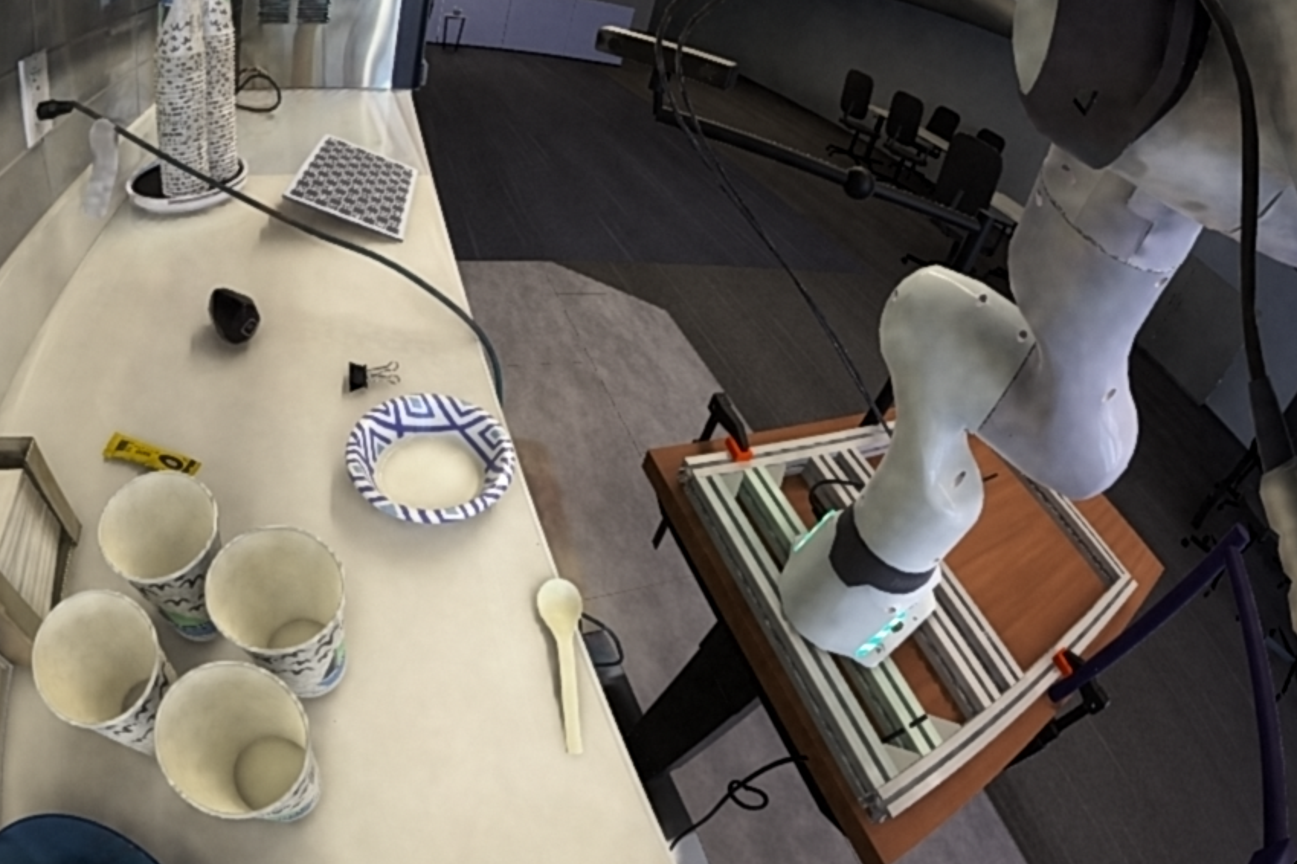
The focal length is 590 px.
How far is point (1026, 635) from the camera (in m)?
0.64
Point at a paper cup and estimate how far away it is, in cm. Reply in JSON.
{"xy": [157, 535], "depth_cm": 33.3}
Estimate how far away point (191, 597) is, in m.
0.29
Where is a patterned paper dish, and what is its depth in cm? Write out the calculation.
Pixel: (441, 449)
Edge pixels: (346, 458), (514, 458)
Apparent size = 514 − 346 = 168 px
True size ≈ 14.8 cm
Depth = focal length × true size ÷ apparent size = 590 × 14.8 ÷ 168 = 52.0 cm
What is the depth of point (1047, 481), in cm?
36.7
